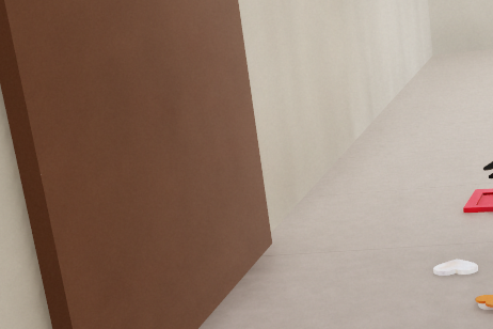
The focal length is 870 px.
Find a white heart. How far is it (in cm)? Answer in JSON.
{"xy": [467, 266], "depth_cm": 178.2}
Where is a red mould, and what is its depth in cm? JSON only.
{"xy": [482, 197], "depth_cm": 234.5}
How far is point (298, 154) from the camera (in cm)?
261.8
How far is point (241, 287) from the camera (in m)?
1.859
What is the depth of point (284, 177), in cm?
244.4
